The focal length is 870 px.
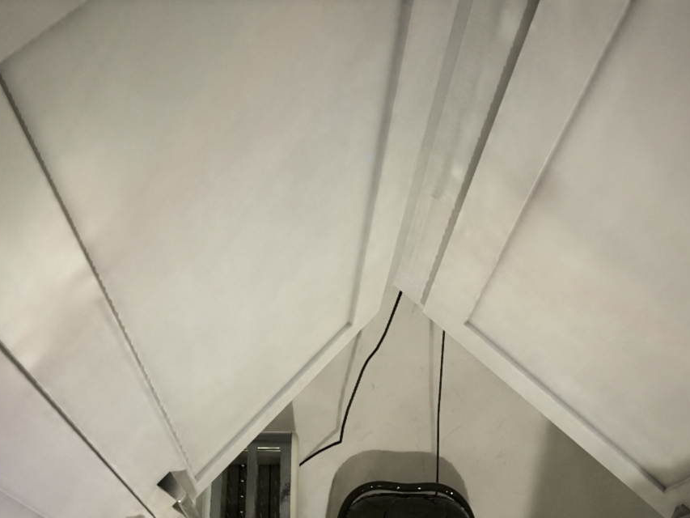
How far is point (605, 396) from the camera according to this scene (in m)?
0.996

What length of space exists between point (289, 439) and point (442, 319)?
424 mm

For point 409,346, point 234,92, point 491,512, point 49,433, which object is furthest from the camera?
point 409,346

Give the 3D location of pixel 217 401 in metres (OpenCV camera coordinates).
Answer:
(-0.128, 0.143, 0.873)

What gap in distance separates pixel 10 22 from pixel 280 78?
0.731 feet

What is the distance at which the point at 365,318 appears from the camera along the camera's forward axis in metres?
1.136

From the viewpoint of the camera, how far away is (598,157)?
71.7cm

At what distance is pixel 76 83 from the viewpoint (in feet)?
1.195

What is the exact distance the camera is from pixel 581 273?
85.5 centimetres

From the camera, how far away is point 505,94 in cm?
73.3

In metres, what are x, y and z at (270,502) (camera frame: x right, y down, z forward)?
(-0.130, 0.426, 1.527)

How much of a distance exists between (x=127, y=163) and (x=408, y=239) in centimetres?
69.7

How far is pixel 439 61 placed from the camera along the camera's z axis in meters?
0.685

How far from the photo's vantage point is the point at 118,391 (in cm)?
61.6

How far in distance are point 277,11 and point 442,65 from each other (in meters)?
0.334

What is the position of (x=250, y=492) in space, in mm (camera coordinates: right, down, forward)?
(-152, 375, 1399)

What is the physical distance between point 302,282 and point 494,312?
314 mm

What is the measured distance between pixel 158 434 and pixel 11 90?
0.480 m

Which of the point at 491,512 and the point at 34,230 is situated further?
the point at 491,512

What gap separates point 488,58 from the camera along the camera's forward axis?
749 millimetres

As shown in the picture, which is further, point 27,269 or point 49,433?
point 49,433

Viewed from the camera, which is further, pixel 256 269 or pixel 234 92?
pixel 256 269

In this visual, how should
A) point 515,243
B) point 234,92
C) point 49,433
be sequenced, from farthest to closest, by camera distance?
point 515,243 > point 49,433 > point 234,92
